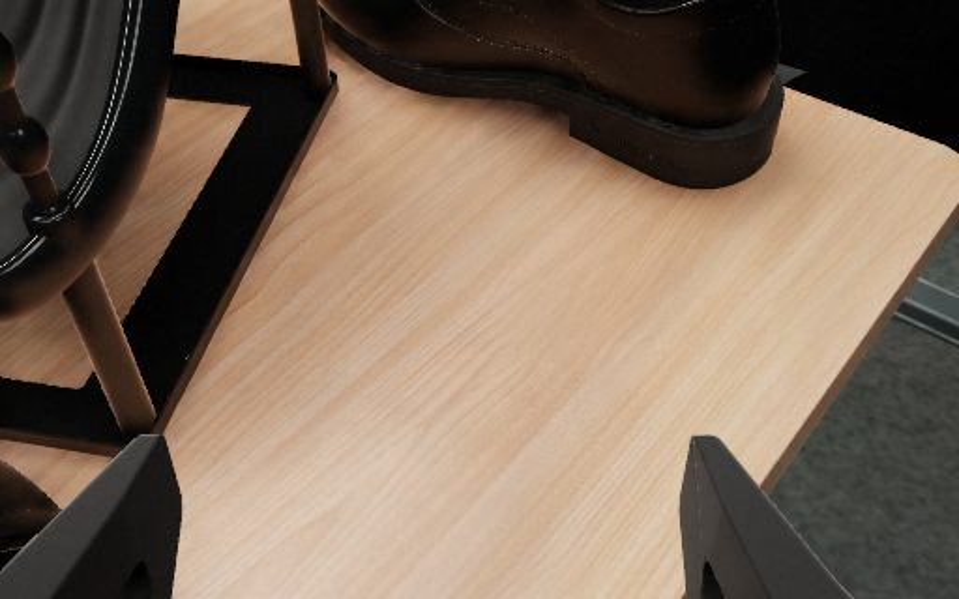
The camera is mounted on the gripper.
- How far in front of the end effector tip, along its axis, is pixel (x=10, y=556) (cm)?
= 14
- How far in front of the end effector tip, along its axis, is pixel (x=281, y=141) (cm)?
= 38
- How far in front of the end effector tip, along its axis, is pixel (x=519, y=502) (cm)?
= 17
